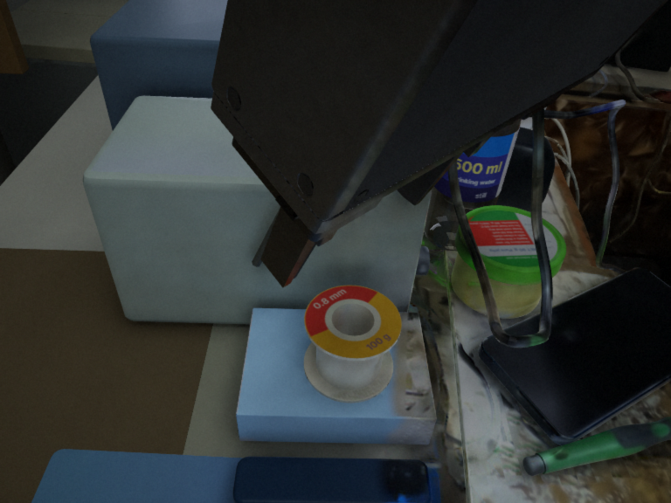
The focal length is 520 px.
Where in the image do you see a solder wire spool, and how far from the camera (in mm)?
(355,375), 267 mm

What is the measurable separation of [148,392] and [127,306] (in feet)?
0.192

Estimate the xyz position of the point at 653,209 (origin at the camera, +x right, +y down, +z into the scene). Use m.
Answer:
(0.522, -0.069, 0.850)

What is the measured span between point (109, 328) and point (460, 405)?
0.740 feet

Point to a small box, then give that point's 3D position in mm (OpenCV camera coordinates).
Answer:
(283,410), at (-27, 82, 266)

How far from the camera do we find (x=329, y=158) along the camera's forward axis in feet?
0.338

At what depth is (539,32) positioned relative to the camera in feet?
0.349

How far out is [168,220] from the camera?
28.3 centimetres

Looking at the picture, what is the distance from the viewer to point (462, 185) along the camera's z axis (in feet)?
1.242

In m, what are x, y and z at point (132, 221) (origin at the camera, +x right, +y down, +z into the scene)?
(-0.111, -0.016, 0.283)

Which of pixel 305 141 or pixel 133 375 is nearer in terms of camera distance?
pixel 305 141

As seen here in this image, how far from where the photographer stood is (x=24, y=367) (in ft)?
1.018

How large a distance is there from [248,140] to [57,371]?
0.841 feet

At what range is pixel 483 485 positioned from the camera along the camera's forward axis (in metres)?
0.268

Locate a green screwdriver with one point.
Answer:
(566, 454)

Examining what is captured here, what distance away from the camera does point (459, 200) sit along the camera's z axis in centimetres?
31.6

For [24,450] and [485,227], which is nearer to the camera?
[24,450]

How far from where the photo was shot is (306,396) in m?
0.273

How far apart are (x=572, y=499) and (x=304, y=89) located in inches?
10.28

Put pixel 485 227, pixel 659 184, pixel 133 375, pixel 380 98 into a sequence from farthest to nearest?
1. pixel 659 184
2. pixel 485 227
3. pixel 133 375
4. pixel 380 98
